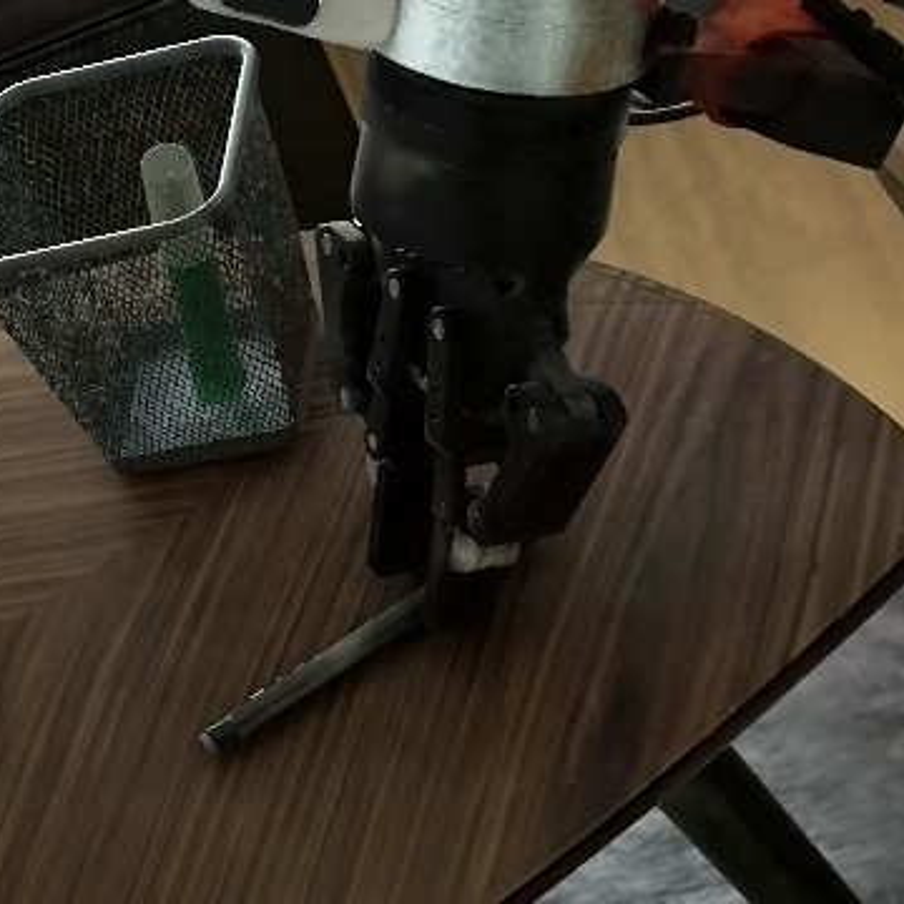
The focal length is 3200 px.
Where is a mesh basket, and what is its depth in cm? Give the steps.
Position in the image: (285, 350)
Endpoints: (77, 68), (173, 466)
Apparent size = √((173 - 77)² + (466 - 68)²) = 409 px
True size ≈ 13.5 cm
Depth = focal length × true size / apparent size = 3200 × 13.5 / 409 = 105.6 cm
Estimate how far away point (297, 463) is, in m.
1.049
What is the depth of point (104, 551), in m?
1.049
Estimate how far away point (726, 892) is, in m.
1.467
